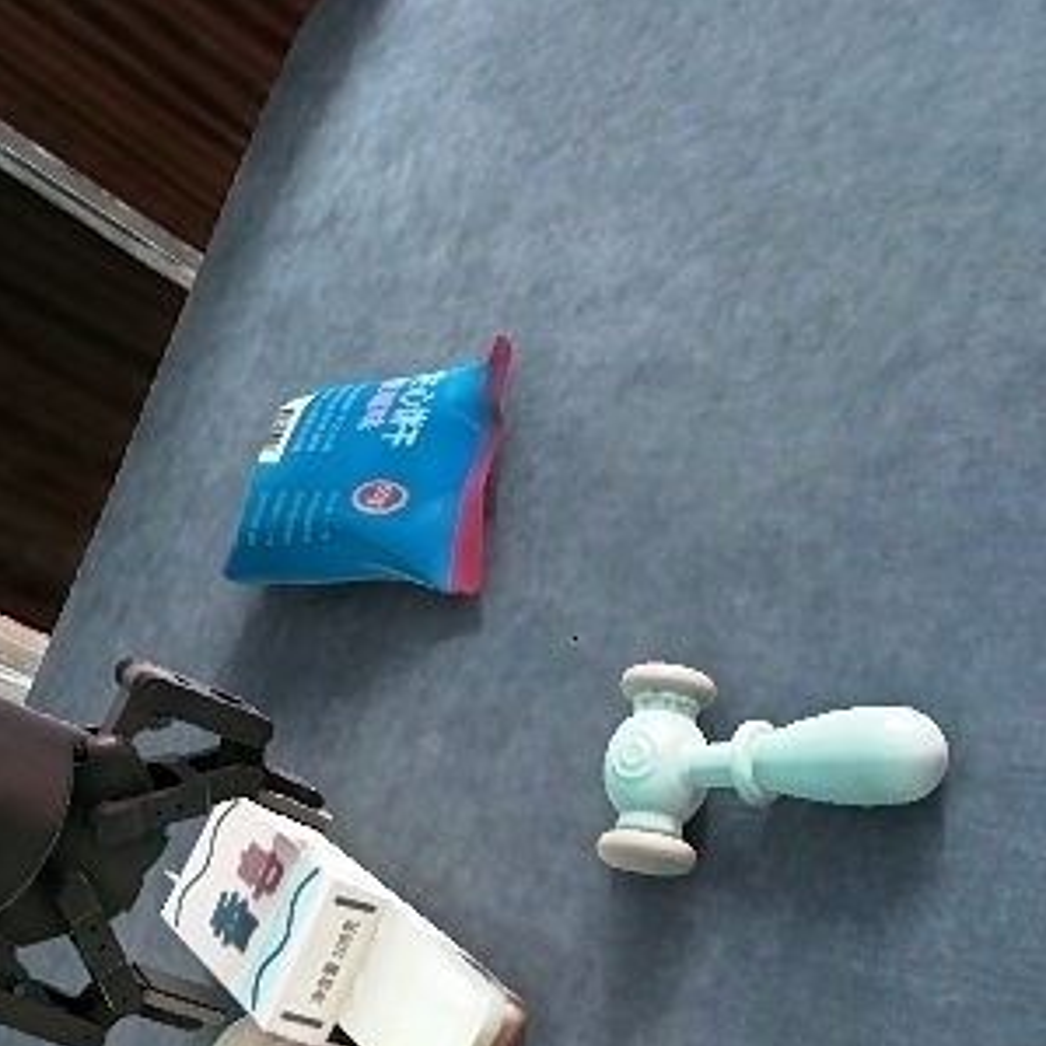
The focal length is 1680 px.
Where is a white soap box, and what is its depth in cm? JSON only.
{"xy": [274, 925], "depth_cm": 64.8}
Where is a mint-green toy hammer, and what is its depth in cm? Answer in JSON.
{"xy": [862, 739], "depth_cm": 52.0}
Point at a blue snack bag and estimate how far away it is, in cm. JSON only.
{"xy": [365, 509], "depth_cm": 75.2}
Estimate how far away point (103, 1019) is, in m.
0.633
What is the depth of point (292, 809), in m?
0.647
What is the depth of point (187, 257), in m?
1.477
